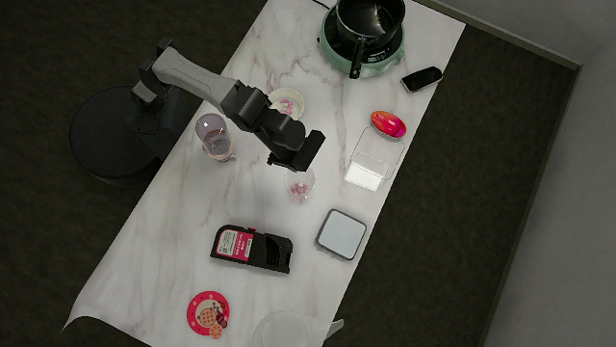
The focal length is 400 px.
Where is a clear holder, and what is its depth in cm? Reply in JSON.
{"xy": [369, 158], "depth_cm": 124.4}
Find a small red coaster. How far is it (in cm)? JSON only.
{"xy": [215, 314], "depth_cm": 109.3}
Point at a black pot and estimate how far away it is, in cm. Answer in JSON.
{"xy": [370, 15], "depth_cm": 131.8}
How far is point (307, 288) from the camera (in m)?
1.12
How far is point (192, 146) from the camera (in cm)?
123.7
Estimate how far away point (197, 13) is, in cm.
221.3
